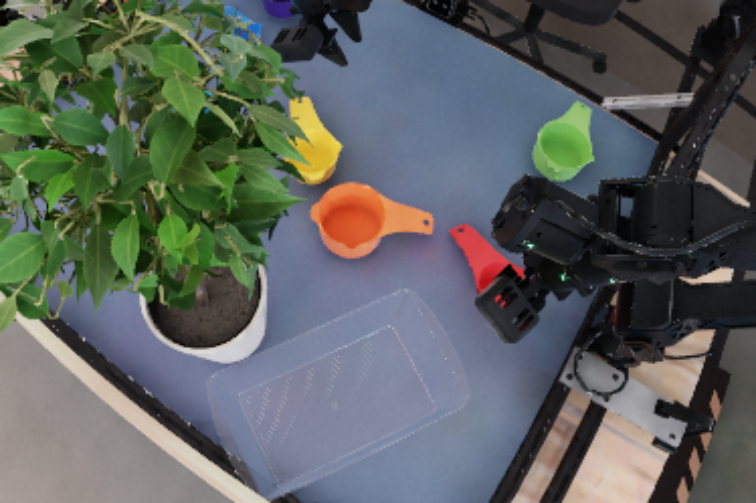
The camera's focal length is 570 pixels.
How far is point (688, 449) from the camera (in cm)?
147.6
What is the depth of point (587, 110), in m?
0.808
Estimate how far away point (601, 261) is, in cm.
42.1
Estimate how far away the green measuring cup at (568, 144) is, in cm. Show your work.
Actual size ≈ 7.8 cm
Edge pixels: (551, 121), (583, 165)
Apparent size = √((583 − 551)² + (165 − 121)²) = 54 px
Depth = focal length × actual size ÷ apparent size = 570 × 7.8 ÷ 54 = 82.3 cm
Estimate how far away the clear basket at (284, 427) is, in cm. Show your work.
Actual size ≈ 25.3 cm
Edge pixels: (222, 445), (451, 343)
Apparent size = √((451 − 222)² + (445 − 343)²) = 251 px
Depth = focal length × actual size ÷ apparent size = 570 × 25.3 ÷ 251 = 57.5 cm
